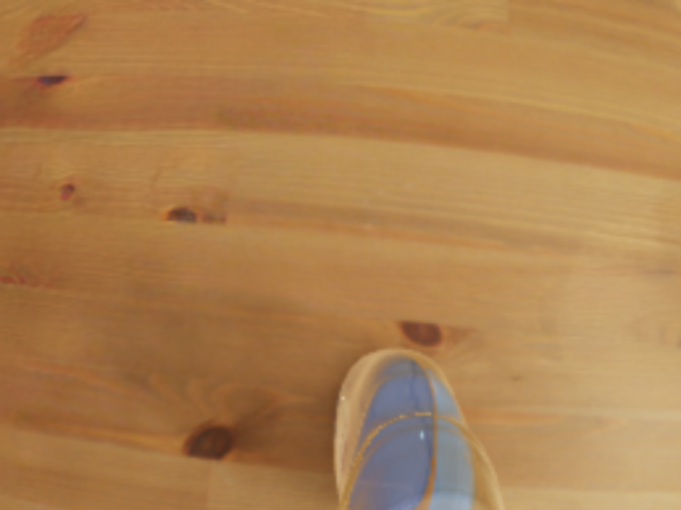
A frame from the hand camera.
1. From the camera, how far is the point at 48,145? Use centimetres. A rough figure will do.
It's about 38 cm away.
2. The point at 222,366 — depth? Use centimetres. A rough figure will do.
Somewhere near 37 cm.
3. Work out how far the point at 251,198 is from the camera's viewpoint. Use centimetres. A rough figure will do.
Close to 38 cm.
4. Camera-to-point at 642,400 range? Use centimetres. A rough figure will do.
Depth: 36 cm.
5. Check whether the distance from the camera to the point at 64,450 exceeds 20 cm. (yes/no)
Yes.
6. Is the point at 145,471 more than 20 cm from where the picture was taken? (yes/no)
Yes.
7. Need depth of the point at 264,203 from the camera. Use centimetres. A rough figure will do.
The camera is 38 cm from the point at 264,203.
